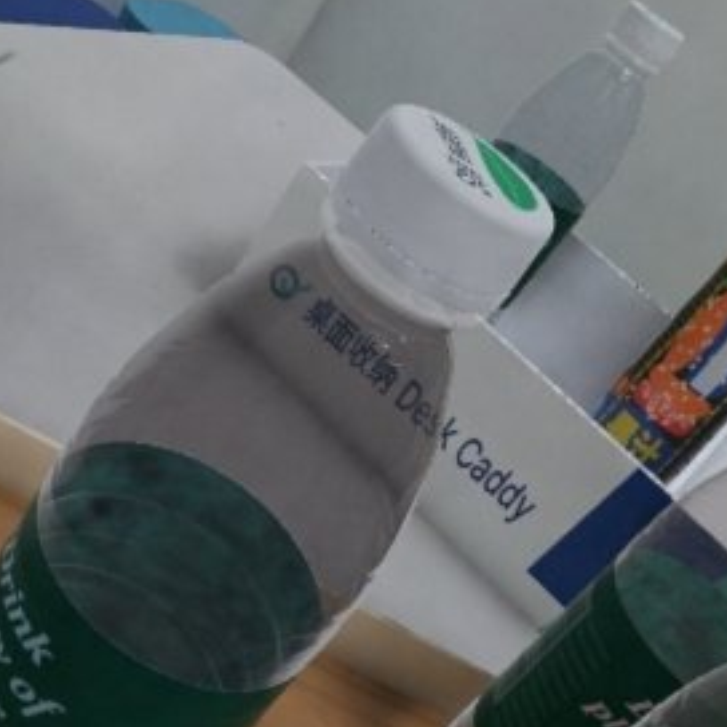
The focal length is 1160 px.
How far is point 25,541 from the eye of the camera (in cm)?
20.4

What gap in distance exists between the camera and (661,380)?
565 millimetres

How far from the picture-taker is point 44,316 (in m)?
0.434

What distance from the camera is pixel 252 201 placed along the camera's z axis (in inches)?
24.66

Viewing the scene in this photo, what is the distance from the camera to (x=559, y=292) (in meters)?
0.635

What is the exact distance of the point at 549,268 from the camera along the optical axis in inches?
25.03

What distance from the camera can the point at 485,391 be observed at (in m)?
0.456

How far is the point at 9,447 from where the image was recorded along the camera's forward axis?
0.340 metres
